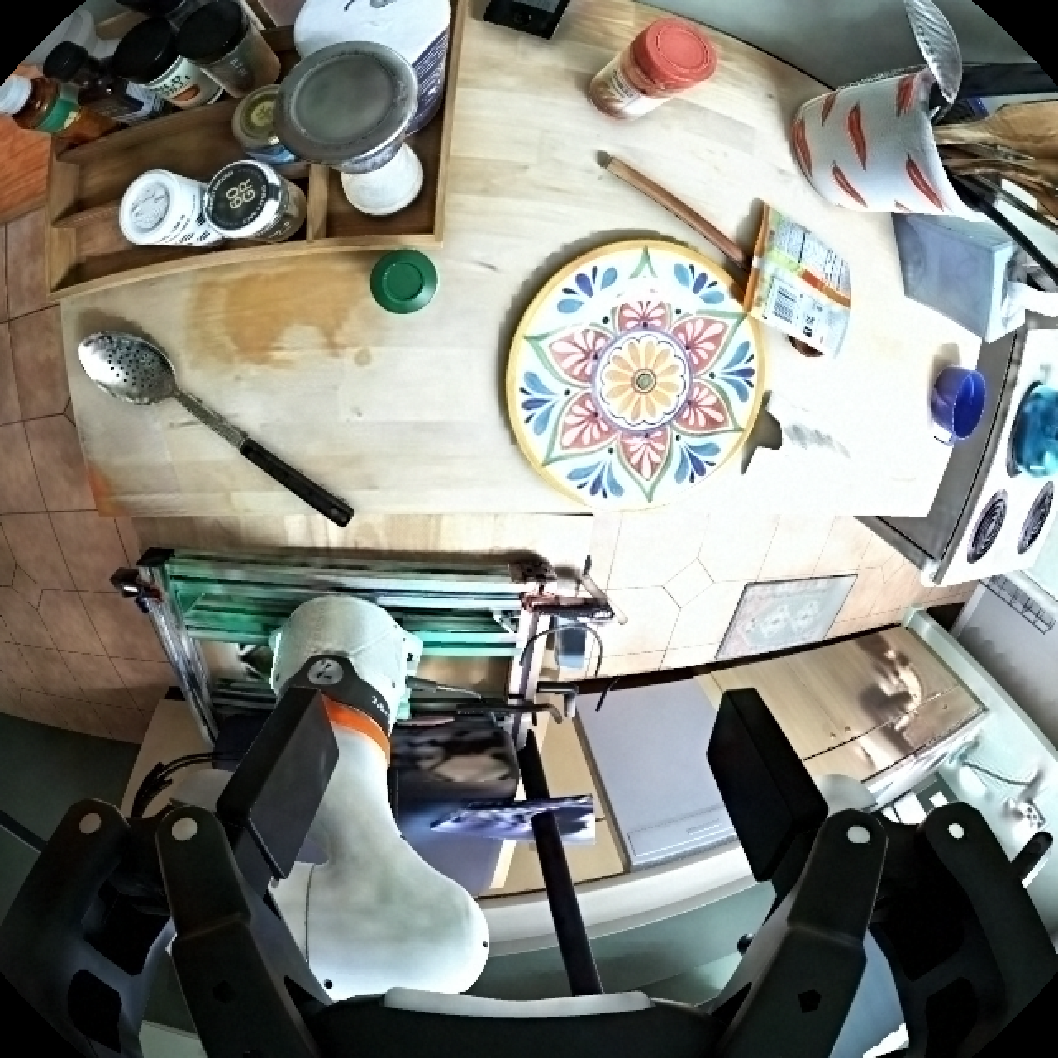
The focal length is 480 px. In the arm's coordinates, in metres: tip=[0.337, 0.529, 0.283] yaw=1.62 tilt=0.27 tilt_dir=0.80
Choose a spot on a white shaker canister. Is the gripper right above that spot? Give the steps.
White shaker canister: at (171, 202)
Going straight down, the gripper lands at: (453, 379)
Error right in the picture ~ -0.177 m
Error up in the picture ~ 0.168 m
Picture right, in the arm's axes = (cos(yaw), sin(yaw)) = (cos(1.62), sin(1.62)) = (-0.049, 0.999)
Picture up, in the arm's axes = (-sin(yaw), cos(yaw)) = (-0.999, -0.049)
Move = error right * picture right + error up * picture up = -0.177 * (-0.049, 0.999) + 0.168 * (-0.999, -0.049) = (-0.159, -0.185) m
New position = tip + move = (0.337, 0.529) + (-0.159, -0.185) = (0.178, 0.344) m
Length of the move = sqrt((-0.159)**2 + (-0.185)**2) = 0.244 m
Lined up (within 0.02 m)? 0.244 >= 0.02, so no
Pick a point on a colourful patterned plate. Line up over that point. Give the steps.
Colourful patterned plate: at (627, 343)
Going straight down, the gripper lands at: (453, 379)
Error right in the picture ~ 0.157 m
Error up in the picture ~ 0.030 m
Picture right, in the arm's axes = (cos(yaw), sin(yaw)) = (cos(1.62), sin(1.62)) = (-0.049, 0.999)
Picture up, in the arm's axes = (-sin(yaw), cos(yaw)) = (-0.999, -0.049)
Move = error right * picture right + error up * picture up = 0.157 * (-0.049, 0.999) + 0.030 * (-0.999, -0.049) = (-0.038, 0.155) m
New position = tip + move = (0.337, 0.529) + (-0.038, 0.155) = (0.299, 0.684) m
Length of the move = sqrt((-0.038)**2 + 0.155**2) = 0.160 m
Lined up before the move (within 0.02 m)? 0.160 >= 0.02, so no
